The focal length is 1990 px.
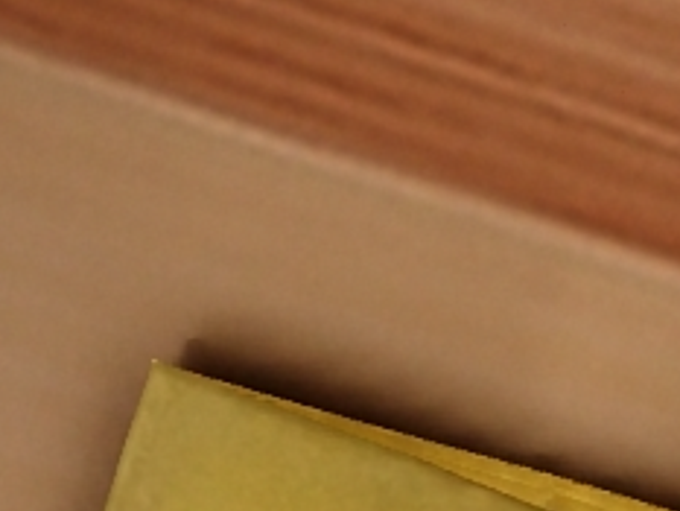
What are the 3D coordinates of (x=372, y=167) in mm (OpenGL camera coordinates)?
(3, 8, -193)

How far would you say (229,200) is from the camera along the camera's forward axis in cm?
19.5

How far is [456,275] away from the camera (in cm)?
19.3

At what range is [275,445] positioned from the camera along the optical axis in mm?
186

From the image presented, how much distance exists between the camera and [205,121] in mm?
195

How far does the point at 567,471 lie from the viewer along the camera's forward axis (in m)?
0.19

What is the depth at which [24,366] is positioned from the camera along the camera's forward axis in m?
0.20

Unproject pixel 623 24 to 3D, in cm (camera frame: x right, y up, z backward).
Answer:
(2.7, 2.2, -19.0)

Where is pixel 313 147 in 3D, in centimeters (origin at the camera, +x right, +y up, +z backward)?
(-0.3, 1.0, -19.4)

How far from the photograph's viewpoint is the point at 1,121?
19.7cm

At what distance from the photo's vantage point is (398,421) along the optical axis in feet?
0.64

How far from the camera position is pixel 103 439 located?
0.20 meters
